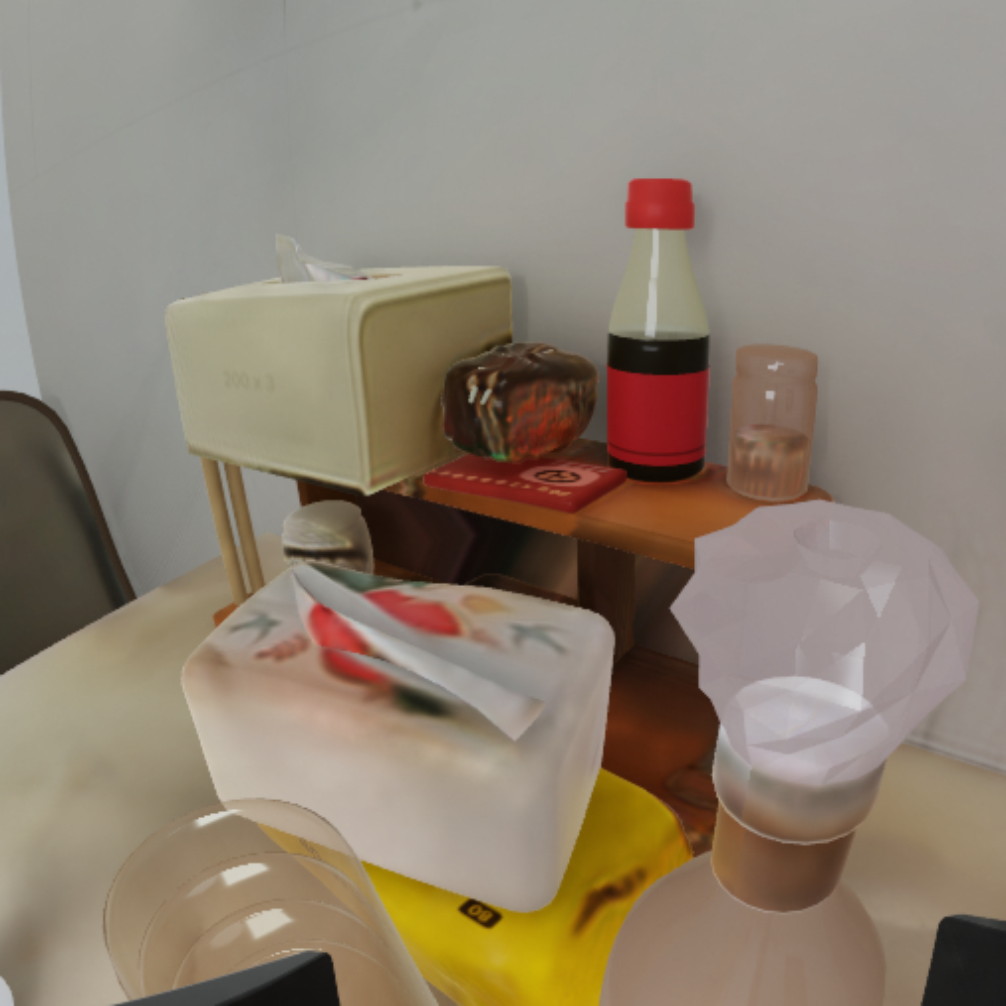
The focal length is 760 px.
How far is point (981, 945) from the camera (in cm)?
6.4
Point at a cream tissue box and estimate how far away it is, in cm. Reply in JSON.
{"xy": [278, 377], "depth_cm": 37.0}
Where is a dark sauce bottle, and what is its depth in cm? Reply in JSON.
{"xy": [637, 405], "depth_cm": 35.8}
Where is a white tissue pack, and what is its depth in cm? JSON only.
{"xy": [377, 677], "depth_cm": 24.0}
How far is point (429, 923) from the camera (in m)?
0.252
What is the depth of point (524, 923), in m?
0.249
